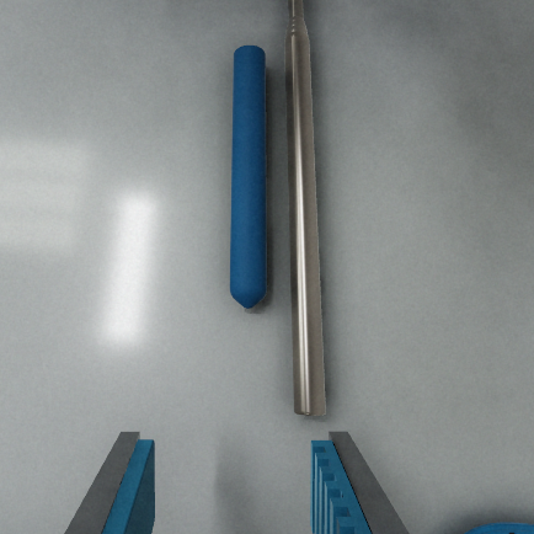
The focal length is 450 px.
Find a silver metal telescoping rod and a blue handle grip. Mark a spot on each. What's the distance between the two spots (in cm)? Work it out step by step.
Silver metal telescoping rod: pixel (314, 386), depth ≈ 13.7 cm
Blue handle grip: pixel (247, 86), depth ≈ 16.3 cm
Difference across the image ≈ 10.0 cm
Depth difference = 16.3 - 13.7 = 2.6 cm
Total distance = sqrt(difference across the image^2 + depth difference^2) = sqrt(10.0^2 + 2.6^2) = 10.3 cm
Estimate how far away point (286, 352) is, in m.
0.15
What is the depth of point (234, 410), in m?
0.14
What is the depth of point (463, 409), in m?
0.14
